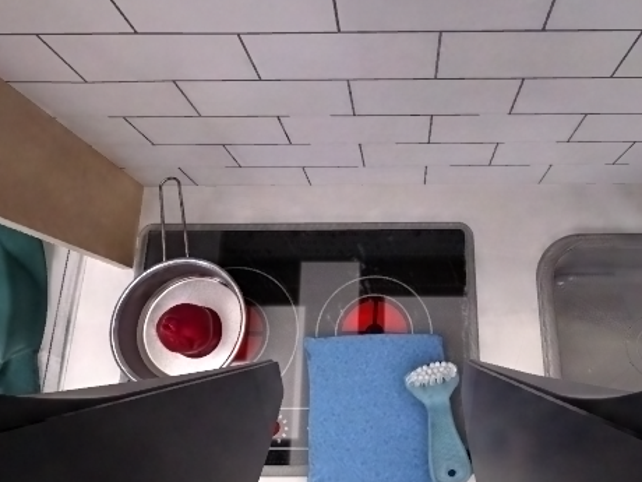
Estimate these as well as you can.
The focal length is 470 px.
**Question:** Could you estimate how far the surface at 473,38 is from the camera? Reply in plain English.
**Answer:** The surface at 473,38 sits 22.6 cm from the camera.

**Question:** Camera distance of the blue cloth seen at 369,387? Reply in plain English.
**Answer:** The blue cloth seen at 369,387 lies at roughly 35.4 cm from the camera.

**Question:** Which one is farther, camera-wise: the light blue utensil seen at 440,439 or the silver metal pot seen at 124,333? Reply in plain English.
**Answer:** Between the light blue utensil seen at 440,439 and the silver metal pot seen at 124,333, the one lying at greater depth is the silver metal pot.

